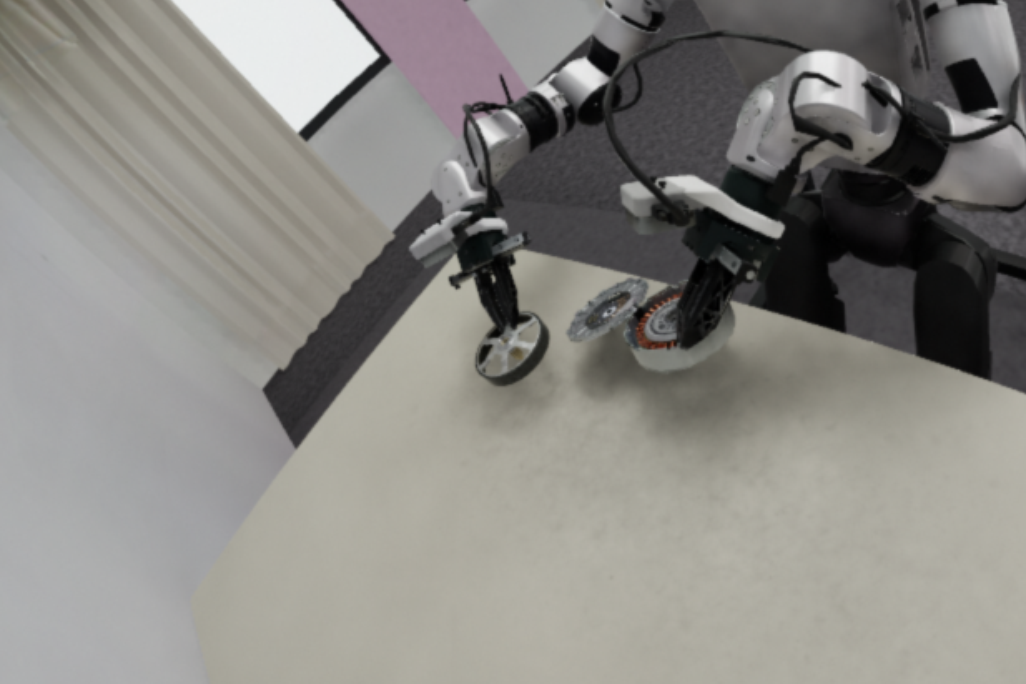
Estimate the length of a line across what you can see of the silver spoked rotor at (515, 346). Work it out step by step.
Physical size ≈ 8.3 cm
Endpoints: (484, 378), (541, 320)
Size in pixels = √((541 - 484)² + (378 - 320)²) = 81 px
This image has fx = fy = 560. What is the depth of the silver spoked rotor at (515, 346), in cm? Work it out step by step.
Distance = focal length · physical size / size in pixels = 560 · 8.3 / 81 = 57.4 cm
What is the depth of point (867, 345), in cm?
41.9
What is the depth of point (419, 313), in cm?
85.5
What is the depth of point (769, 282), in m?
0.73
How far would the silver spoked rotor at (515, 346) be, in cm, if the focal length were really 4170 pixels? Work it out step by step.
Distance = focal length · physical size / size in pixels = 4170 · 8.3 / 81 = 427.3 cm
